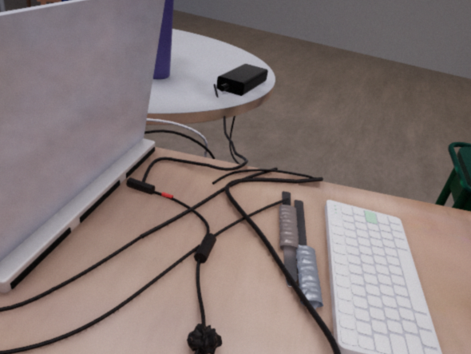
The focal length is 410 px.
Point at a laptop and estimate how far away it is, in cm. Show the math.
Location: (69, 108)
Opposite edges: (47, 3), (47, 254)
Apparent span = 254 - 3 = 251 px
Physical span ≈ 24.9 cm
Depth = focal length · physical span / apparent span = 410 · 24.9 / 251 = 40.7 cm
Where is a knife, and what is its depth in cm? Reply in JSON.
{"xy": [308, 284], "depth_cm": 46.1}
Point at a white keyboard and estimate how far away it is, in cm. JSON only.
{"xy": [366, 257], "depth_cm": 51.9}
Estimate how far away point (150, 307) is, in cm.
41.6
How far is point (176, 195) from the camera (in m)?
0.590
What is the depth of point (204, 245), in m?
0.482
